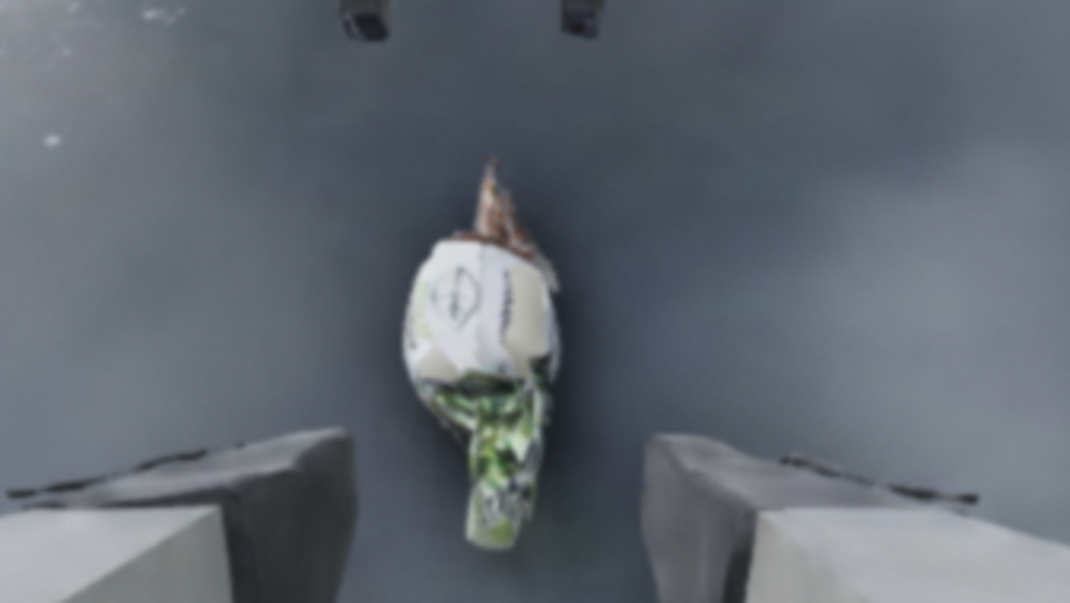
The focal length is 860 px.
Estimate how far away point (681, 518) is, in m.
0.07
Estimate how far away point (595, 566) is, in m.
0.10
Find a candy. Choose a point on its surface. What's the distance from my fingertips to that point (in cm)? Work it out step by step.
Where the fingertips would meet: at (499, 566), depth ≈ 7.5 cm
Candy: at (506, 477), depth ≈ 10.0 cm
Ahead = object depth − fingertip depth = 10.0 − 7.5 = 2.5 cm
Right of the fingertips ≈ 0.0 cm
Down from the fingertips ≈ -0.1 cm
Straight-line distance = √(ahead² + right² + down²) = √(2.5² + 0.0² + (-0.1)²) = 2.5 cm
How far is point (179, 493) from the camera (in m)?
0.05
